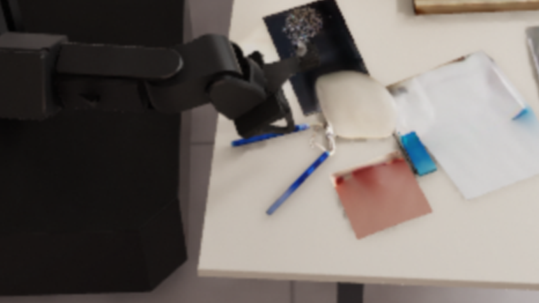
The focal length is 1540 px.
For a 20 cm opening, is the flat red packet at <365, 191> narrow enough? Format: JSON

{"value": true}

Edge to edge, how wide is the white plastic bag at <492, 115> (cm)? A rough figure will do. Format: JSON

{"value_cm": 16}

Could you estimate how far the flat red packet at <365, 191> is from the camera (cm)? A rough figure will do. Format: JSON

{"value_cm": 199}

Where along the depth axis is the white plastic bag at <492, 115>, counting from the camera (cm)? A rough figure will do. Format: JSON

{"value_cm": 208}

